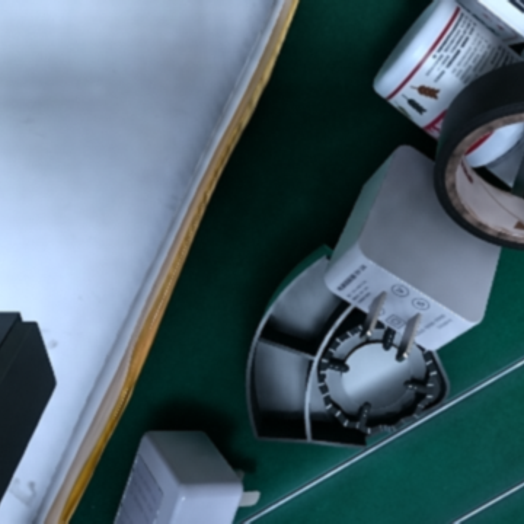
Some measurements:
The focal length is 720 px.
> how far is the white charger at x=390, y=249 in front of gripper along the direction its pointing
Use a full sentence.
Depth-wise, along the approach, the white charger at x=390, y=249 lies in front of the fingers by 8.5 centimeters.
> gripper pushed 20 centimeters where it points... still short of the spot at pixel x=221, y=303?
No
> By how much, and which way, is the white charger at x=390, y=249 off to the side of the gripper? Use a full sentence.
The left/right gap between the gripper fingers and the white charger at x=390, y=249 measures 2.1 centimeters to the right.
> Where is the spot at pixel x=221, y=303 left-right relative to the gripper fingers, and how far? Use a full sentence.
To be in line with the spot at pixel x=221, y=303, the fingertips should slide 3.7 centimeters to the left.
